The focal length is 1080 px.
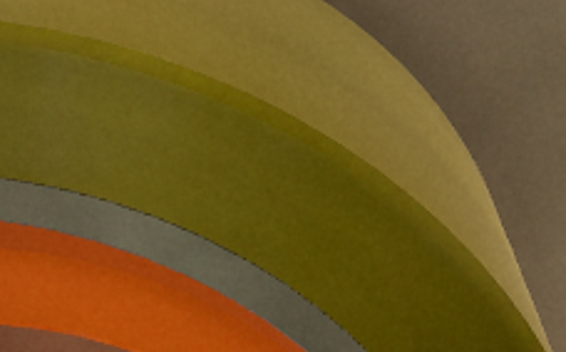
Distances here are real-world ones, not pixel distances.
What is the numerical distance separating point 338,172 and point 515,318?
17 mm

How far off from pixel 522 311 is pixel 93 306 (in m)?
0.031

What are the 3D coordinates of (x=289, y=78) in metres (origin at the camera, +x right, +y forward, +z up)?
(0.000, 0.080, 0.007)

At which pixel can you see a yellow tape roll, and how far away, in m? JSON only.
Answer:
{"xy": [100, 38], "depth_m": 0.072}

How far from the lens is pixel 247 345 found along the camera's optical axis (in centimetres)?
7.9

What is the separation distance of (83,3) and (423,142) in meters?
0.031

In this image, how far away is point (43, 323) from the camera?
78mm

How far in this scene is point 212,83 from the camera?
0.072m

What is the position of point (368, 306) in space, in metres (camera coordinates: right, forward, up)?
(0.006, 0.077, -0.009)

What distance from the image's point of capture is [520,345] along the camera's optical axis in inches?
3.05

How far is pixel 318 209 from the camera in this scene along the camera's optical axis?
0.243ft

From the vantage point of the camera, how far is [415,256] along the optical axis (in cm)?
7.5

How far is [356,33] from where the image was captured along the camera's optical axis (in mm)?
110

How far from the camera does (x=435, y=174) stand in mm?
86
